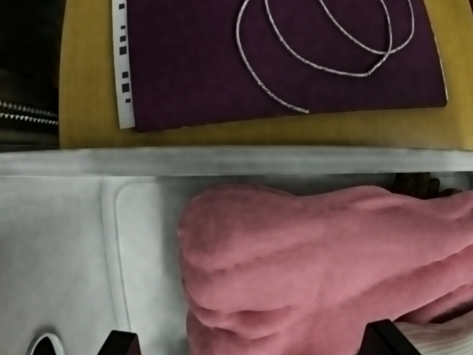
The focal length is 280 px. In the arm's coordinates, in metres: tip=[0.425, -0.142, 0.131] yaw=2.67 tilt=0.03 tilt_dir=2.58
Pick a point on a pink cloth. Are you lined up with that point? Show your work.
Pink cloth: at (313, 265)
Where the gripper would land: (238, 279)
Offset right in the image ≈ 0.036 m
Offset up in the image ≈ 0.004 m
Image right, in the arm's axes = (cos(yaw), sin(yaw)) = (cos(2.67), sin(2.67)) = (-0.891, 0.454)
Image up, in the arm's axes = (-sin(yaw), cos(yaw)) = (-0.454, -0.891)
Move = offset right · image right + offset up · image up = 0.036 · (-0.891, 0.454) + 0.004 · (-0.454, -0.891) = (-0.034, 0.013) m
New position = tip + move = (0.425, -0.142) + (-0.034, 0.013) = (0.391, -0.129) m
Distance to move = √((-0.034)² + 0.013²) = 0.036 m
Lined up (within 0.02 m)? 0.036 ≥ 0.02, so no
